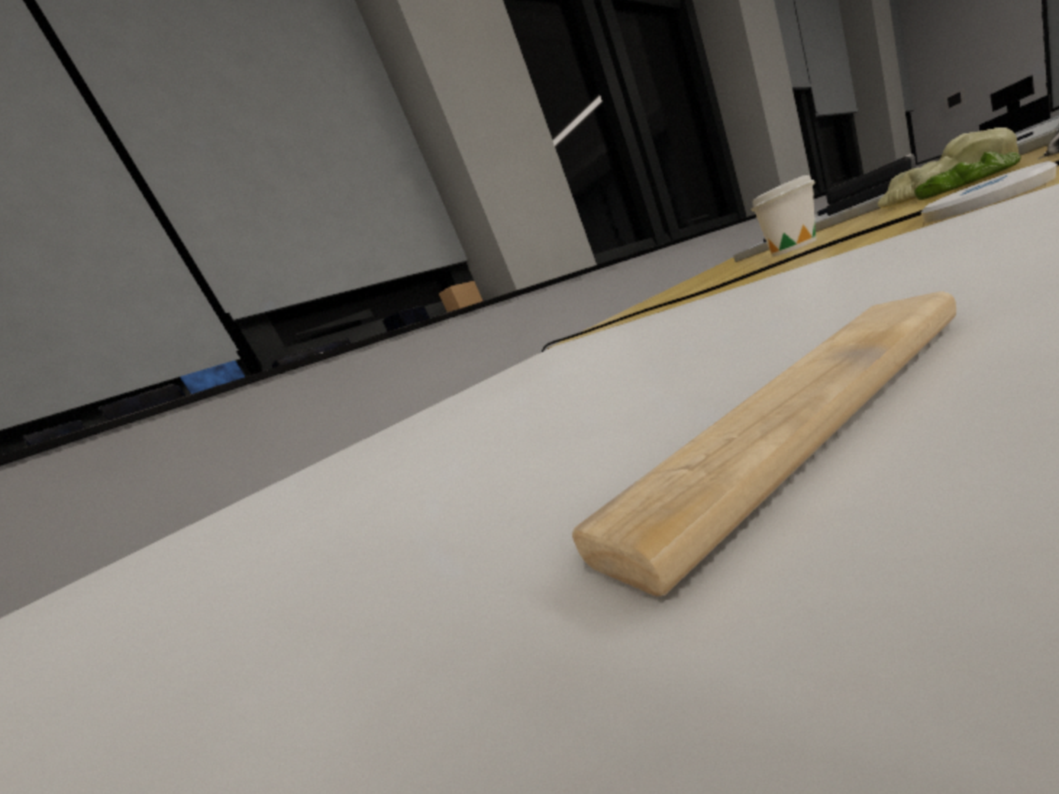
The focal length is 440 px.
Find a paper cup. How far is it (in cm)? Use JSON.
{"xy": [794, 229], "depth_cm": 59.1}
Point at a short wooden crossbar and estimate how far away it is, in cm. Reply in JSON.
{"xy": [685, 493], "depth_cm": 8.3}
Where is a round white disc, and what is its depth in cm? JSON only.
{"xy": [943, 210], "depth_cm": 33.5}
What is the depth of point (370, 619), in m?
0.112
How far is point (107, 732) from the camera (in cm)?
11.2
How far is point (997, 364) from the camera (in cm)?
10.4
